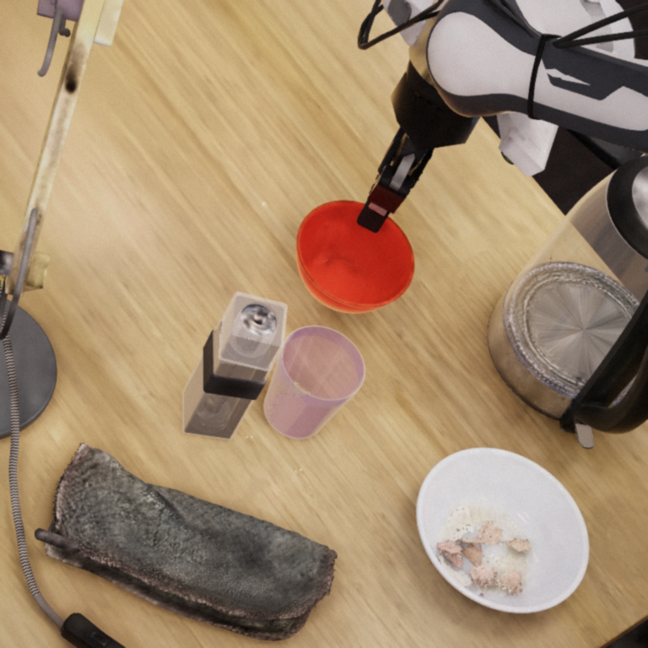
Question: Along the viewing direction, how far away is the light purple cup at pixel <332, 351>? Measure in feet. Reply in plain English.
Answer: The light purple cup at pixel <332, 351> sits about 6.2 ft away.

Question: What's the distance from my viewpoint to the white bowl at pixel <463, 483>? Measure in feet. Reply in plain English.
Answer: Roughly 6.2 ft from the viewpoint.

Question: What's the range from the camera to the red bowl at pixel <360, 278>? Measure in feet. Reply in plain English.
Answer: The camera is 6.5 ft from the red bowl at pixel <360, 278>.

